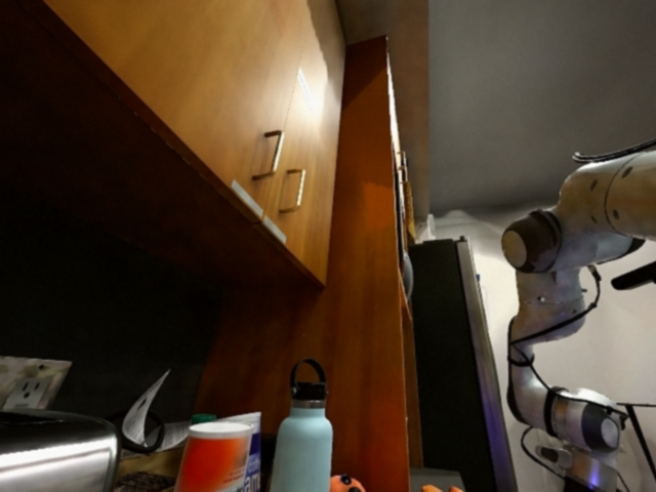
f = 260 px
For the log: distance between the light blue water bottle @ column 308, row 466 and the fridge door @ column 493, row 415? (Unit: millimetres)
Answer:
924 mm
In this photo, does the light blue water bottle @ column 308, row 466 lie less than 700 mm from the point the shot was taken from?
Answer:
yes
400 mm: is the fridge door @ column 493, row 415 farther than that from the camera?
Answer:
yes
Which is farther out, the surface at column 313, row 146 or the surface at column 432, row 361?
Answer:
the surface at column 432, row 361
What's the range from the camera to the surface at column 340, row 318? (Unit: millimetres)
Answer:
622 mm
